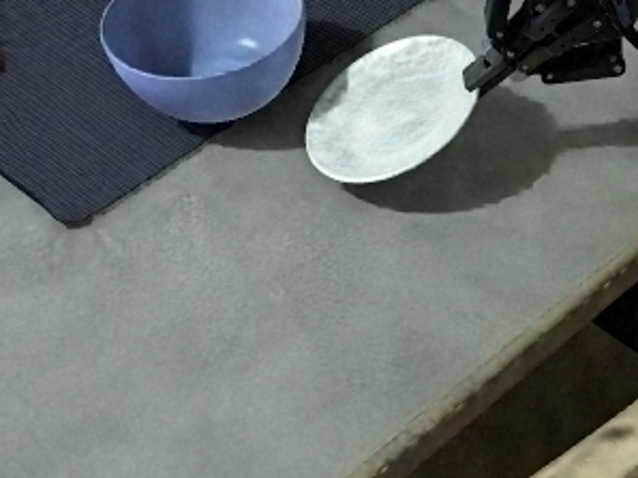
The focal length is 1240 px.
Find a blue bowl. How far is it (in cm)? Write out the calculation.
Location: (163, 46)
Opposite edges: (100, 39), (304, 39)
Span in pixels = 304 - 100 = 204 px
Physical span ~ 14.8 cm
Distance = focal length * physical span / span in pixels = 1240 * 14.8 / 204 = 90.0 cm
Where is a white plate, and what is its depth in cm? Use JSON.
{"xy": [350, 127], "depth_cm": 91.1}
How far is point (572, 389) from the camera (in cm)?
114.7
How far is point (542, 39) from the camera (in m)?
0.867
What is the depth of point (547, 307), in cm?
82.0
